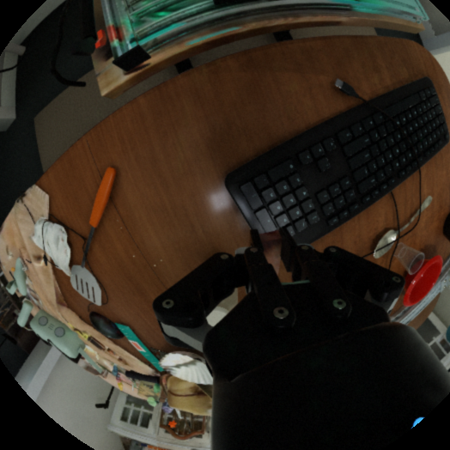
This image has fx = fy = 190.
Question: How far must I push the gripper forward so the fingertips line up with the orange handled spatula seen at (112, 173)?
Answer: 3.3 inches

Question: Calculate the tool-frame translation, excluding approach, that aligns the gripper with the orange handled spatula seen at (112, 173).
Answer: left by 7.8 inches and up by 2.1 inches

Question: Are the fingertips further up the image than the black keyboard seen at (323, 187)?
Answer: no

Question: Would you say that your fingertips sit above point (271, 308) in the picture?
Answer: yes

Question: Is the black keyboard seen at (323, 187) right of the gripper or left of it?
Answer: right

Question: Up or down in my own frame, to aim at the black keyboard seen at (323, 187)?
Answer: up

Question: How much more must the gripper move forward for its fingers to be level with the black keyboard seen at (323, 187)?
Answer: 3.2 inches

